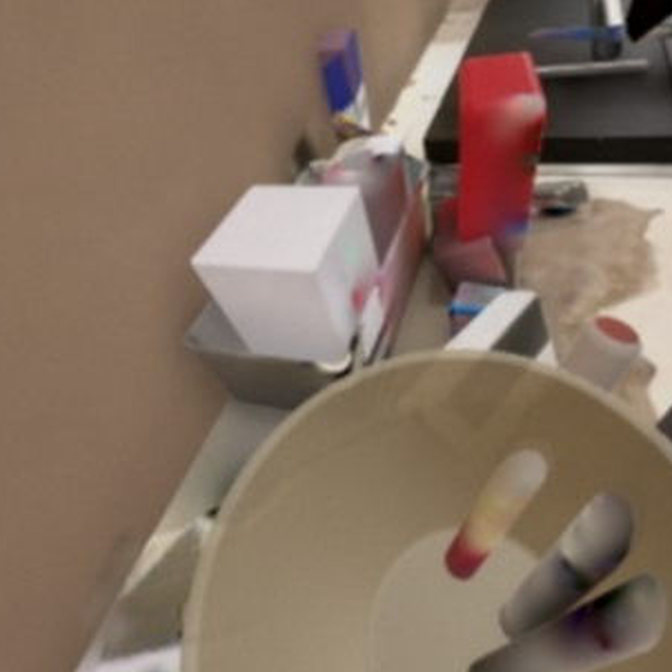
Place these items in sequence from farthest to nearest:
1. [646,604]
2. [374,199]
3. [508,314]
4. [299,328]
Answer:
[374,199], [299,328], [508,314], [646,604]

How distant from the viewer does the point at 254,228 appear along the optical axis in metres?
0.20

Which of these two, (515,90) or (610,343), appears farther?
(515,90)

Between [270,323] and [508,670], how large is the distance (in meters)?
0.16

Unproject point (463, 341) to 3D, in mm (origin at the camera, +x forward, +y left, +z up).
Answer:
(164, -55, -2)

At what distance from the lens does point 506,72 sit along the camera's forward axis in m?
0.19

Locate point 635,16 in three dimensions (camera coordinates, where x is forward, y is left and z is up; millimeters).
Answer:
(273, -220, 229)

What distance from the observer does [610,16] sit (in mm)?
364

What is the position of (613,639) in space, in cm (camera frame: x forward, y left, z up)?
(8.6, -6.4, -6.8)

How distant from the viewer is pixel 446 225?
243mm

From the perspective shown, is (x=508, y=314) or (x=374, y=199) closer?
(x=508, y=314)

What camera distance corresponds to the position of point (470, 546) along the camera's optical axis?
0.465ft

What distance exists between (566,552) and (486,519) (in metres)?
0.03

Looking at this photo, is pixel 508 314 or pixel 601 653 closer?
pixel 601 653

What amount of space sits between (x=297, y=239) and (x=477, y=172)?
0.296 ft

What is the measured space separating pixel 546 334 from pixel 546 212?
14.0cm

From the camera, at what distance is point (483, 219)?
20.9 cm

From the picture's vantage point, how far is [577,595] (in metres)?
0.11

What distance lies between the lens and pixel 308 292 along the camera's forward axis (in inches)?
7.17

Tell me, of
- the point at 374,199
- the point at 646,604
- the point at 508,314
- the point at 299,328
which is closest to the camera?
the point at 646,604

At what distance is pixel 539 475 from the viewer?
0.11 m

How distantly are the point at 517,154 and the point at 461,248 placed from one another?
55 millimetres

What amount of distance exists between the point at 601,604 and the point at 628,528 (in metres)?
0.02
